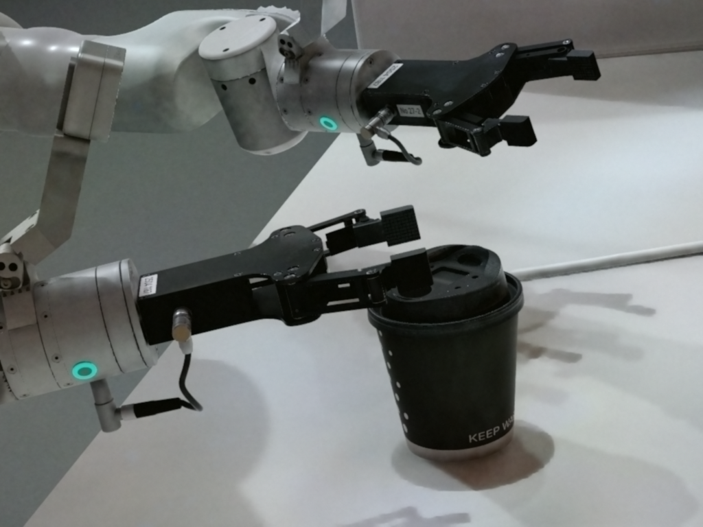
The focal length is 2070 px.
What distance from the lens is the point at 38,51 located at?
1584 mm

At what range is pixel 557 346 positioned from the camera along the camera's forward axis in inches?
51.88

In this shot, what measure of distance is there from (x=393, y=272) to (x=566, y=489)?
18.7cm

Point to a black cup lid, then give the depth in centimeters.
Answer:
(456, 288), 115.7 centimeters

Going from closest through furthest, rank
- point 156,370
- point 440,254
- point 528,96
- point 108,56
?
point 108,56 → point 440,254 → point 156,370 → point 528,96

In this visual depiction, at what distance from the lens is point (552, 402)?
1241mm

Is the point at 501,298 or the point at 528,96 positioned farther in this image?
the point at 528,96

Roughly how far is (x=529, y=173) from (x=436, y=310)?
20.34 inches

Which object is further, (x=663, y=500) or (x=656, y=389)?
(x=656, y=389)

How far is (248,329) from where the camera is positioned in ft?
4.615

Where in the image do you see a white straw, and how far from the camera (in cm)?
[644, 253], 143.2 cm

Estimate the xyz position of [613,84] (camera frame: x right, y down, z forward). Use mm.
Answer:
(233, -159, 1840)

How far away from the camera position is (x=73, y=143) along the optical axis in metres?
1.020

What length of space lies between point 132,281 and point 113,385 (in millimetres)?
1987

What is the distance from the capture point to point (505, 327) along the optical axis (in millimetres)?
1158

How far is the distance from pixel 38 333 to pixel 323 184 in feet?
2.151

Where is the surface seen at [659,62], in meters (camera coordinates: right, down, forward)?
(0.281, -0.184, 1.890)

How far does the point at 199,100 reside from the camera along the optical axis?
151.2 cm

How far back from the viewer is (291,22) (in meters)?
1.476
